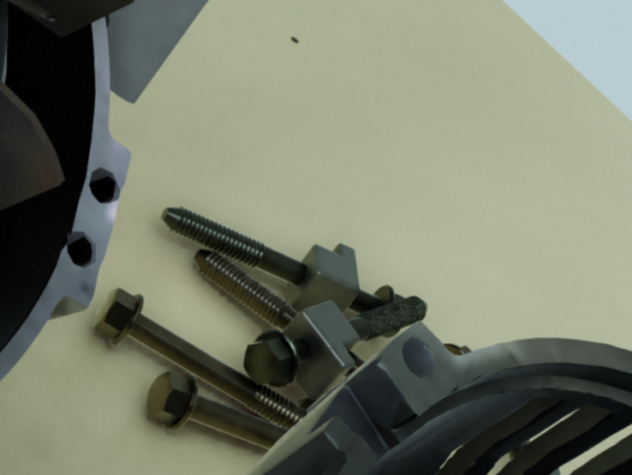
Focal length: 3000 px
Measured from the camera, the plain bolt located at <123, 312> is 50.7 centimeters away.
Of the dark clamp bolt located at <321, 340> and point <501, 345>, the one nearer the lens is point <501, 345>.
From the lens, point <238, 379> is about 51.5 centimeters away.
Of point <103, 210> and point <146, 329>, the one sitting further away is point <146, 329>.
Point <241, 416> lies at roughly 50.6 centimeters from the camera.
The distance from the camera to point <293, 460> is 38.5 centimeters.
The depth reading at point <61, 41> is 43.9 centimeters.
